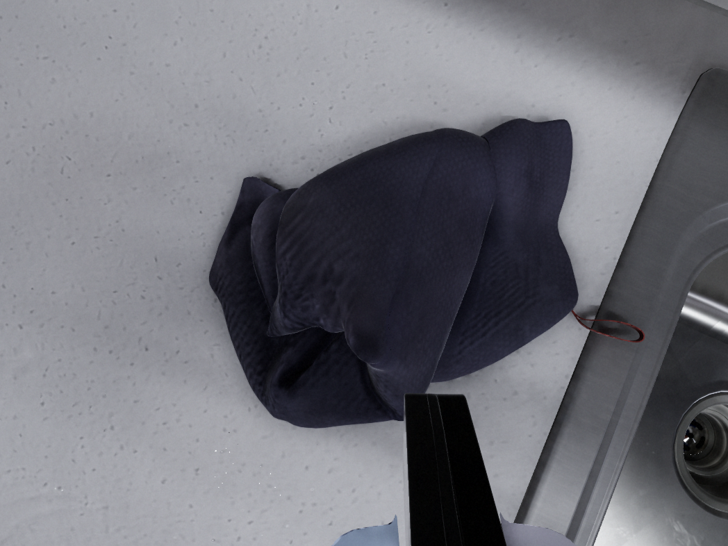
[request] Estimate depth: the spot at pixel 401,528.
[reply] 23.0 cm
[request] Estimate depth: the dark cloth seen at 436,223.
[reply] 19.2 cm
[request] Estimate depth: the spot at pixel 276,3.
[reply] 26.8 cm
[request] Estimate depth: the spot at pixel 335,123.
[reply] 25.7 cm
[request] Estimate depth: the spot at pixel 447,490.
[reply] 5.6 cm
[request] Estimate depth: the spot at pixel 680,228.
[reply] 23.1 cm
